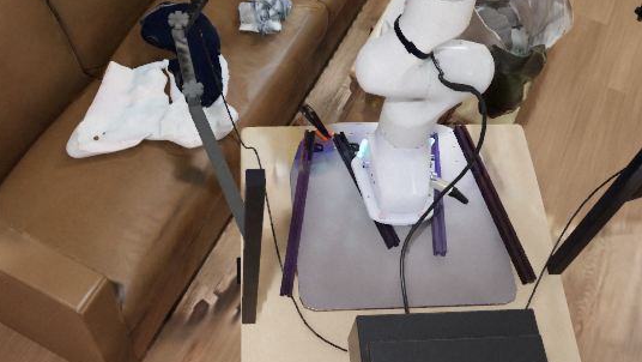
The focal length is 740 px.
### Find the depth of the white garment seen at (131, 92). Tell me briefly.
Somewhere near 2.08 m.

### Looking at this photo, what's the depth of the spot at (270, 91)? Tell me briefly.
2.17 m or so.

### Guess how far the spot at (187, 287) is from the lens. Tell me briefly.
2.29 m or so.

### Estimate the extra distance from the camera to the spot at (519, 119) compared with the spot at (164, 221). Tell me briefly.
It's 0.85 m deeper.

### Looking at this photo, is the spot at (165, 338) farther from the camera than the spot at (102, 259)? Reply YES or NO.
YES

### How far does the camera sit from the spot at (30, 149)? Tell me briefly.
Looks like 1.97 m.

